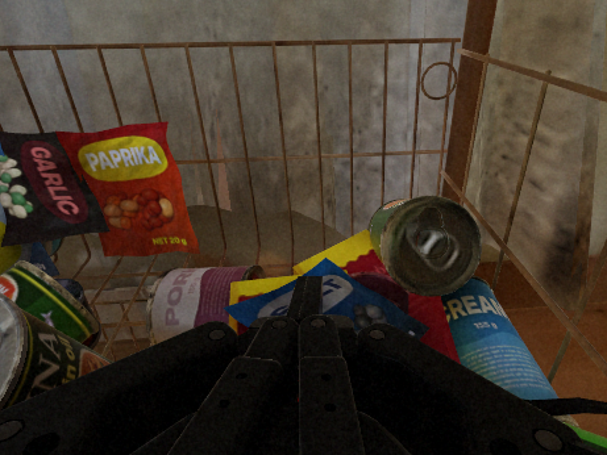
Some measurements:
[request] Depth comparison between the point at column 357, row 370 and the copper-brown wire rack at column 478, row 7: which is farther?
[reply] The copper-brown wire rack at column 478, row 7 is farther.
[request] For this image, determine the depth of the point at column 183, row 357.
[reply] The depth is 4.1 inches.
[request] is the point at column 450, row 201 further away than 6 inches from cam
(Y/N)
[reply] Y
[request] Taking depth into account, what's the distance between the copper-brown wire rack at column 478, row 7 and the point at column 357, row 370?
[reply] About 9.7 inches apart.
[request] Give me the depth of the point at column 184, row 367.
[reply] It's roughly 4.1 inches from the lens.
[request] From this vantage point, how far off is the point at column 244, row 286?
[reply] About 8.2 inches from the camera.
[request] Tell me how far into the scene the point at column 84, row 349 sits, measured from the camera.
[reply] It's 5.9 inches away.
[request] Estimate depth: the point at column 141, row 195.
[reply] Approximately 9.9 inches.
